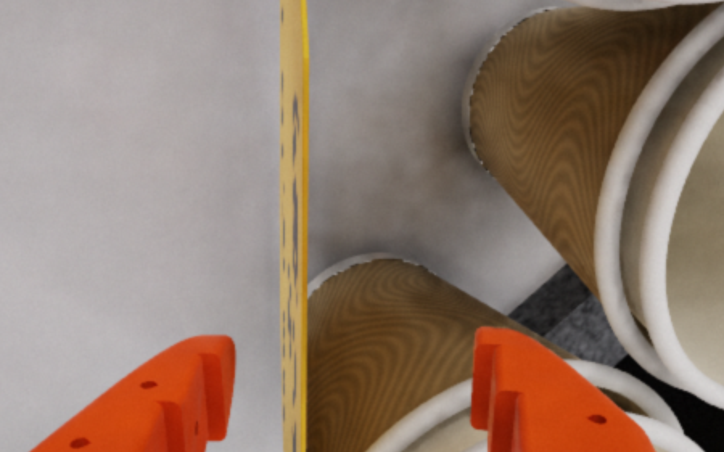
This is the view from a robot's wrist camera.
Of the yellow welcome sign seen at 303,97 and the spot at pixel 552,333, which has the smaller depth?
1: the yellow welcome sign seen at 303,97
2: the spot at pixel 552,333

1

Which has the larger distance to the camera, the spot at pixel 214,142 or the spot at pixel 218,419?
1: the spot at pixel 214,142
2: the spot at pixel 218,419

1

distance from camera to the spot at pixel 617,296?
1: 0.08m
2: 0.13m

2

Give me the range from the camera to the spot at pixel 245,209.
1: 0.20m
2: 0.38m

1

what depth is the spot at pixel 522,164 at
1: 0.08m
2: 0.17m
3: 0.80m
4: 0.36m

2

